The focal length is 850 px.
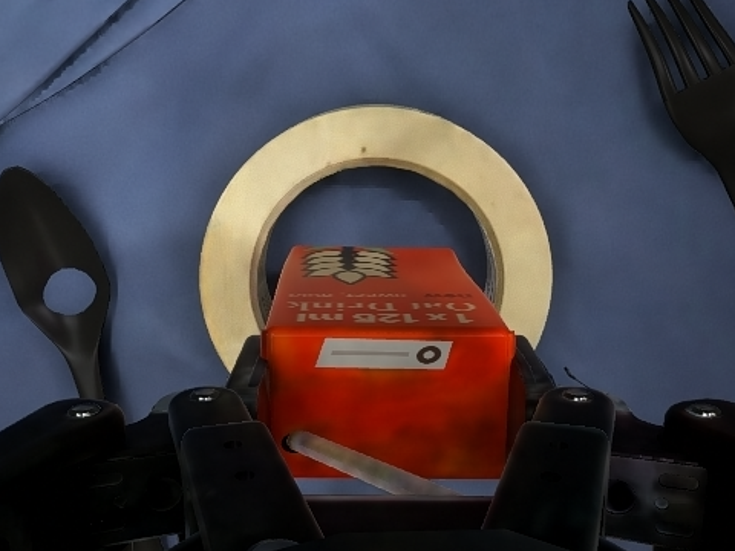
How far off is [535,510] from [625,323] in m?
0.22

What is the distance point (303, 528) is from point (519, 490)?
2.6 cm

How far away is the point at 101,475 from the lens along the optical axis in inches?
5.15

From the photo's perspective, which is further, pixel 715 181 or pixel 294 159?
pixel 715 181

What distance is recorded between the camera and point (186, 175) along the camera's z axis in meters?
0.29

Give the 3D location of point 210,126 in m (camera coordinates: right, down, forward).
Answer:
(-0.052, -0.049, 0.283)

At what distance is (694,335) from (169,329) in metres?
0.18

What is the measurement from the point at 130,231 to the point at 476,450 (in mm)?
168

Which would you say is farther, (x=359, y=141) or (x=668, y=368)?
(x=668, y=368)

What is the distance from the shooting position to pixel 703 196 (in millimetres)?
289

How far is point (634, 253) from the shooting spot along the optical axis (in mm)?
292

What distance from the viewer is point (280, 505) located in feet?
0.31

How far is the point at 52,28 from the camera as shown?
0.27 meters

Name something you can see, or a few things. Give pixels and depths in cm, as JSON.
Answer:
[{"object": "black plastic spoon", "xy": [28, 244], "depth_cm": 29.0}, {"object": "straw", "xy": [363, 464], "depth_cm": 15.0}, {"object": "black plastic fork", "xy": [705, 120], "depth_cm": 27.1}]

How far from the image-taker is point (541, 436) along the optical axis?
0.11 meters

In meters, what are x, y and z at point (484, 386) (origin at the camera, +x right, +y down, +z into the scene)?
(0.023, 0.022, 0.165)

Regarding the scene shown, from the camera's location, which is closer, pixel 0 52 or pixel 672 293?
pixel 0 52

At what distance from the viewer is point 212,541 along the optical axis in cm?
9.0
